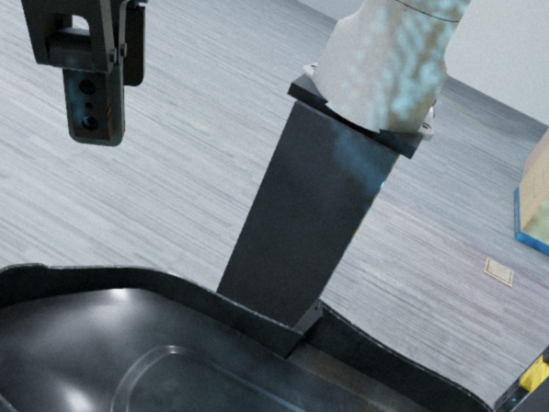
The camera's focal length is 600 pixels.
> How far is the surface at (129, 29) from me, looking through this camera?
It's roughly 0.28 meters from the lens.
> Quick check: how far is the surface at (129, 29) from the surface at (344, 406)?
It comes to 0.24 meters.
> I'd like the distance from the camera to the surface at (344, 406).
Close to 0.35 meters.
> Can you tell how far the surface at (428, 333) is from the camera?
It's 1.82 meters away.
> Which has the larger depth value, the surface at (6, 364) or the surface at (168, 154)?
The surface at (168, 154).
